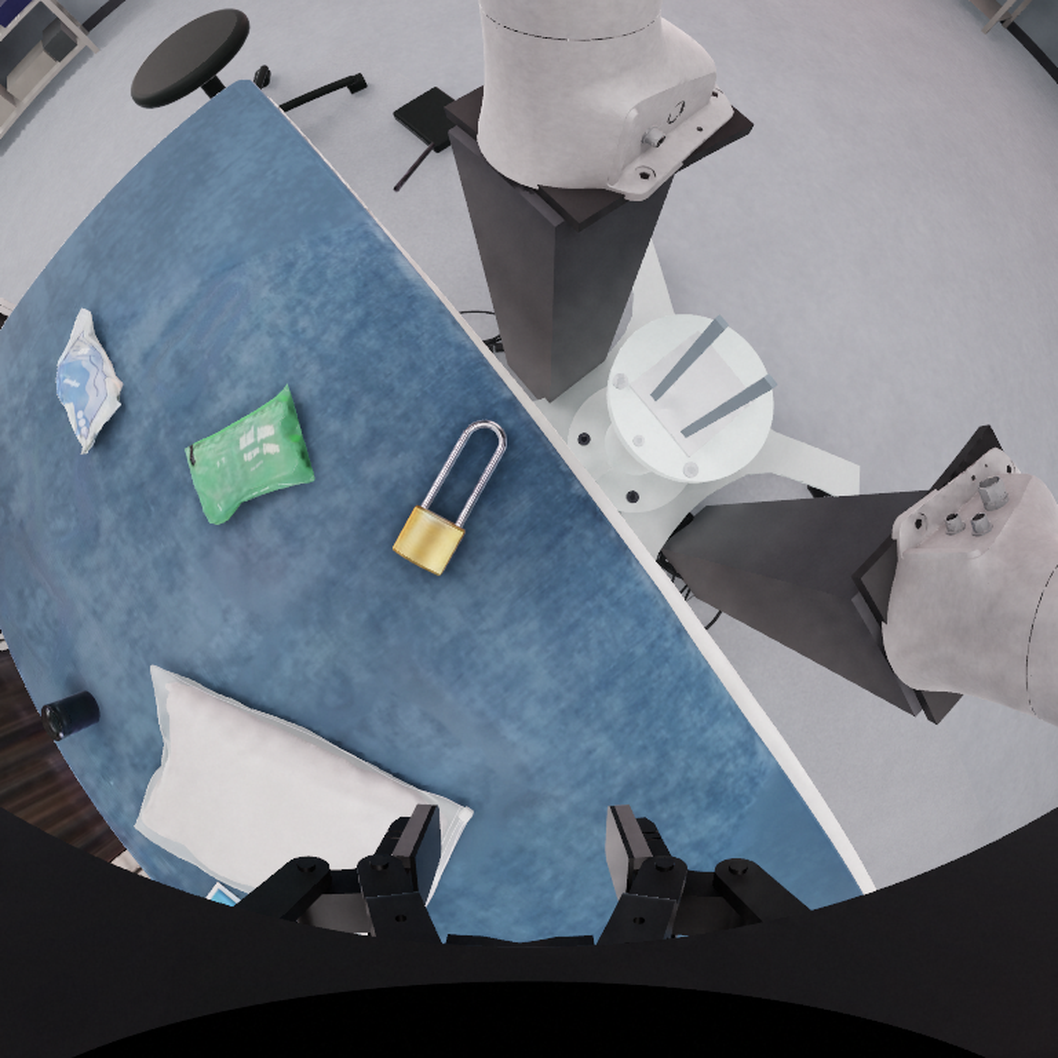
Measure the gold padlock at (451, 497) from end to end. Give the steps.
Real span ≈ 10.6 cm
Endpoints: (415, 564), (494, 422)
Span in pixels = √((494 - 415)² + (564 - 422)²) = 162 px
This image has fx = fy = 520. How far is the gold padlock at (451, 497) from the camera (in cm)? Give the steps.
Depth = focal length · real span / span in pixels = 520 · 10.6 / 162 = 34.0 cm
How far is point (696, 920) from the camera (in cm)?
10.0
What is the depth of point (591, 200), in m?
0.326
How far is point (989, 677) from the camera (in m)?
0.226
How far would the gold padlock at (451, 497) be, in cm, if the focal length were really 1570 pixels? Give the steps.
Depth = focal length · real span / span in pixels = 1570 · 10.6 / 162 = 102.7 cm
